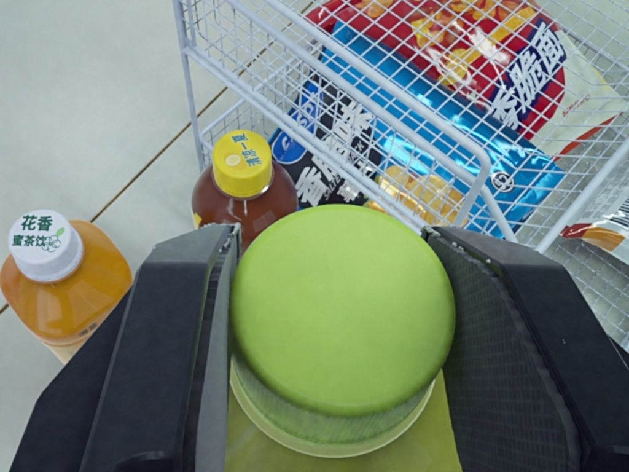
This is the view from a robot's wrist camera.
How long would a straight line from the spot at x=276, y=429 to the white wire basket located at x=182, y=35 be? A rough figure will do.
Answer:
About 31 centimeters
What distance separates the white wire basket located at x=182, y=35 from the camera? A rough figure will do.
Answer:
About 36 centimeters
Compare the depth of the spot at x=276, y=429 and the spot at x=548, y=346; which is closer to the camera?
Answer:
The spot at x=548, y=346
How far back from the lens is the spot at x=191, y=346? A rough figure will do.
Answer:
About 6 centimeters
